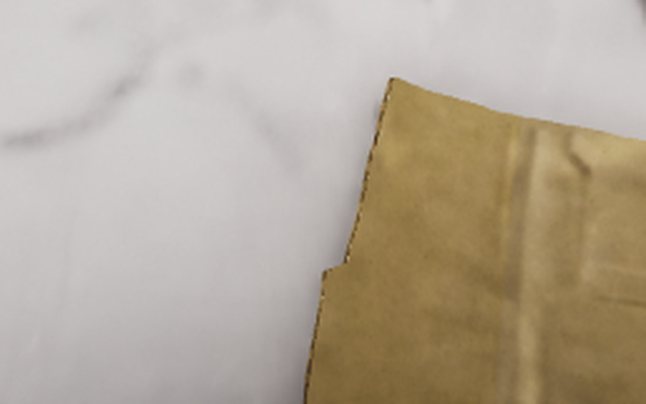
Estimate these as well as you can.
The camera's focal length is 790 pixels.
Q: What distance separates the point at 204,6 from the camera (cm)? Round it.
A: 15 centimetres or so.
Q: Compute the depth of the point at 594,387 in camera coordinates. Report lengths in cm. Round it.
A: About 13 centimetres from the camera.
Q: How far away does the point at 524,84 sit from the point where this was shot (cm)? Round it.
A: Maybe 15 centimetres.
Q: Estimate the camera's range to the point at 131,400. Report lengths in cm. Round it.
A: Roughly 13 centimetres from the viewpoint.
